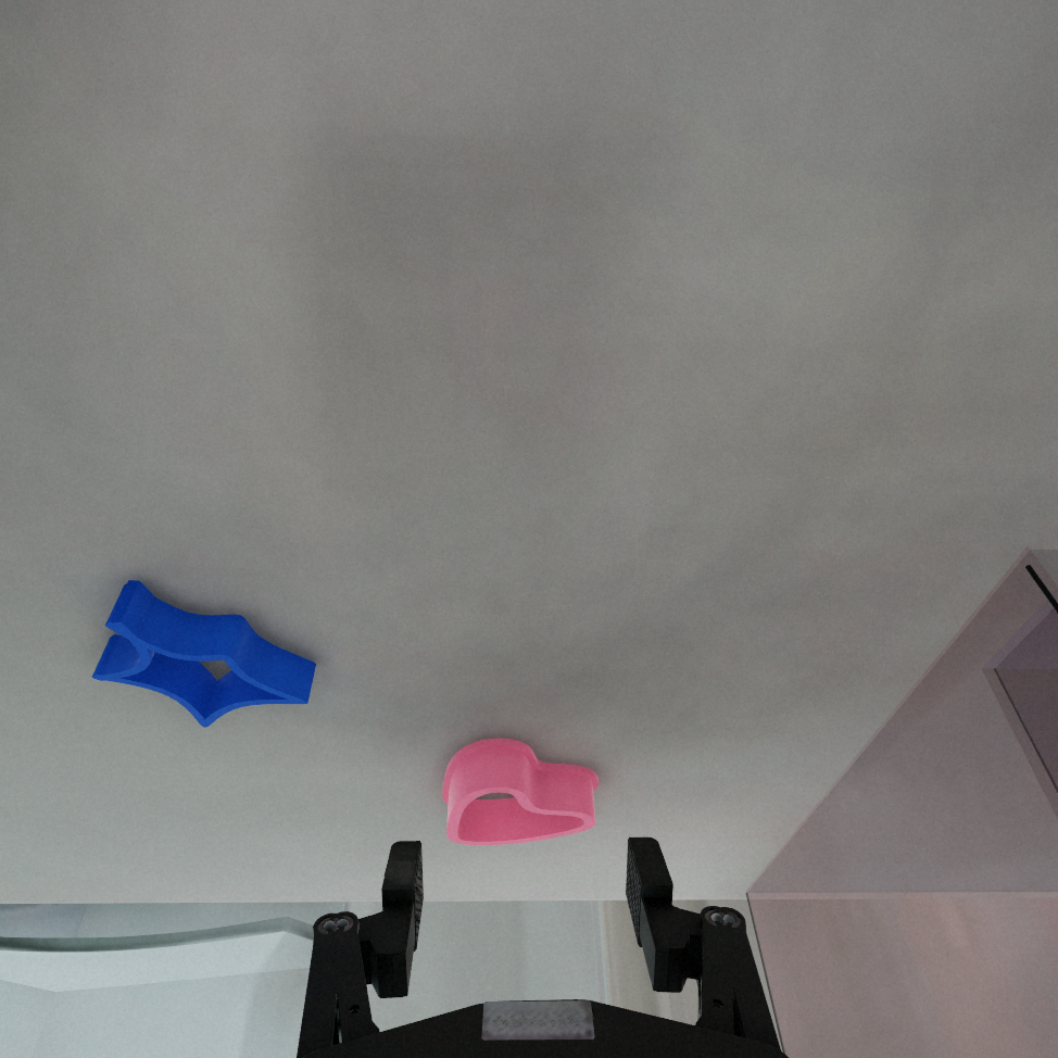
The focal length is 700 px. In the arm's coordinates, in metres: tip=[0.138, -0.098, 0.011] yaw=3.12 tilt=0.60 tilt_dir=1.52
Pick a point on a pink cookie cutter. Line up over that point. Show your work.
Pink cookie cutter: pixel (515, 772)
Going straight down, the gripper lands at: (523, 793)
Offset right in the image ≈ -0.003 m
Offset up in the image ≈ 0.003 m
Image right, in the arm's axes = (cos(yaw), sin(yaw)) = (cos(3.12), sin(3.12)) = (-1.000, 0.022)
Image up, in the arm's axes = (-sin(yaw), cos(yaw)) = (-0.022, -1.000)
Move = offset right × image right + offset up × image up = -0.003 × (-1.000, 0.022) + 0.003 × (-0.022, -1.000) = (0.003, -0.003) m
Goal = tip + move = (0.138, -0.098) + (0.003, -0.003) = (0.141, -0.101) m
Length of the move = √(0.003² + (-0.003)²) = 0.004 m
Lined up already (within 0.02 m)? 0.004 < 0.02, so yes
